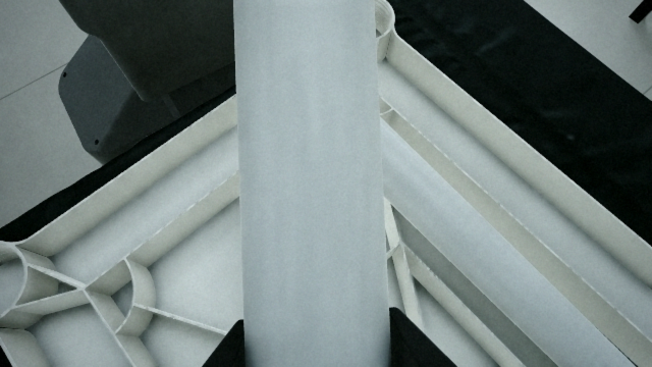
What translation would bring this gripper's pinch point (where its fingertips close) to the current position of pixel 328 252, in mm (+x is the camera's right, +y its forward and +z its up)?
(3, -28, 26)

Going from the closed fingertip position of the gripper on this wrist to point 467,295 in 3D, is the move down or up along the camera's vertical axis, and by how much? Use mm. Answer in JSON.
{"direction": "down", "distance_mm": 47}

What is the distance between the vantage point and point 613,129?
0.38 metres

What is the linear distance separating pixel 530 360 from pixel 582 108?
0.770 feet

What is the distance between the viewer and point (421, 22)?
42.5 centimetres

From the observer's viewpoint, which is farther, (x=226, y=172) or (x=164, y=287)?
(x=226, y=172)

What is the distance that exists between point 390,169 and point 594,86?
26.1 centimetres

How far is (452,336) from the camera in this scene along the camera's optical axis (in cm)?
30.9

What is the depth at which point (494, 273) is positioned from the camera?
0.842ft

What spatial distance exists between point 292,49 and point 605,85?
1.400 ft

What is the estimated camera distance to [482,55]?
0.41m

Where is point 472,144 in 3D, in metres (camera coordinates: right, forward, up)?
(0.130, 0.371, 0.035)

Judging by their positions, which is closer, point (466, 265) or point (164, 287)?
point (466, 265)

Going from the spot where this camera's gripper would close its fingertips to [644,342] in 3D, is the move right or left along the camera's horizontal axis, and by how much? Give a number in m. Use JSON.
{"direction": "right", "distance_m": 0.216}

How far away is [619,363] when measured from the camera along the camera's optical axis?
0.24 m

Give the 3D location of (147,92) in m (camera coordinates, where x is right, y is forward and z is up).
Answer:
(-0.213, 0.496, 0.109)

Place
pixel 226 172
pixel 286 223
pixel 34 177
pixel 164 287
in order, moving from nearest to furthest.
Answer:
pixel 286 223 < pixel 164 287 < pixel 226 172 < pixel 34 177

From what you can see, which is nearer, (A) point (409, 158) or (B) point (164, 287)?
(A) point (409, 158)

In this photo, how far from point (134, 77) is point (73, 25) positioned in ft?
3.80

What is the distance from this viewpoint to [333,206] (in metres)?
0.08

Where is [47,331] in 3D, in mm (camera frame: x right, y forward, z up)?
(-205, 306, -109)

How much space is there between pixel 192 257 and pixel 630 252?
338 millimetres

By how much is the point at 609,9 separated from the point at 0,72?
6.582ft

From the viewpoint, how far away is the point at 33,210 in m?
0.34

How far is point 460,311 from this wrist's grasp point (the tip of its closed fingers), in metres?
0.21

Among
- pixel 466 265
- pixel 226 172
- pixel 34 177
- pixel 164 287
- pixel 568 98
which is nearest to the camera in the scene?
pixel 466 265

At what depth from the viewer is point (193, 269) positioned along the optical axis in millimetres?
325
